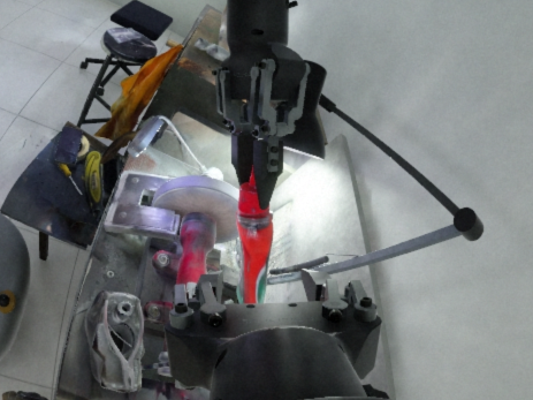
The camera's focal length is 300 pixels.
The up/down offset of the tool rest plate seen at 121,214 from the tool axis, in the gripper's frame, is 31 millimeters up.
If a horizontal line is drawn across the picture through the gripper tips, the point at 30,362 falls below it.
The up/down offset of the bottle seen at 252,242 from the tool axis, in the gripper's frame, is 20 millimeters up.
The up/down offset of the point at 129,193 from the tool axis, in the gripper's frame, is 60 millimeters up.
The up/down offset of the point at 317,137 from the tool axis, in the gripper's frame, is 137 millimeters up.
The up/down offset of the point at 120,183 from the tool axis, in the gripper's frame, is 74 millimeters up.
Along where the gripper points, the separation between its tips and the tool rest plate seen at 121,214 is 160 millimeters.
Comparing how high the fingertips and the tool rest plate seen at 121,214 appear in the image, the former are lower.
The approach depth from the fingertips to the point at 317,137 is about 197 millimeters.
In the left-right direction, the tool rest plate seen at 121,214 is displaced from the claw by 181 millimeters left.
